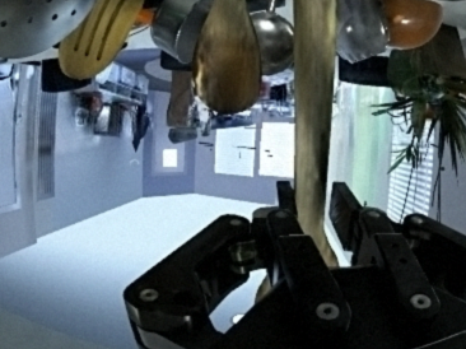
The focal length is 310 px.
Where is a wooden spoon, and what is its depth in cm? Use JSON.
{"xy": [238, 64], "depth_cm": 25.5}
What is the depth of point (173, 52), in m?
0.249
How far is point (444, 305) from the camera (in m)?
0.074
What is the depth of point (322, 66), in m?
0.157
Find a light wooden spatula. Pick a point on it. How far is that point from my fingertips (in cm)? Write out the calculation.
Where the fingertips would meet: at (309, 198), depth ~ 16.9 cm
Light wooden spatula: at (317, 50), depth ~ 15.6 cm
Ahead = object depth - fingertip depth = 15.6 - 16.9 = -1.3 cm
Right of the fingertips ~ 0.3 cm
Down from the fingertips ~ -7.9 cm
Total distance = sqrt(ahead**2 + right**2 + down**2) = sqrt((-1.3)**2 + 0.3**2 + (-7.9)**2) = 8.0 cm
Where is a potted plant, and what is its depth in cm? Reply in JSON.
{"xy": [436, 65], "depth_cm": 60.6}
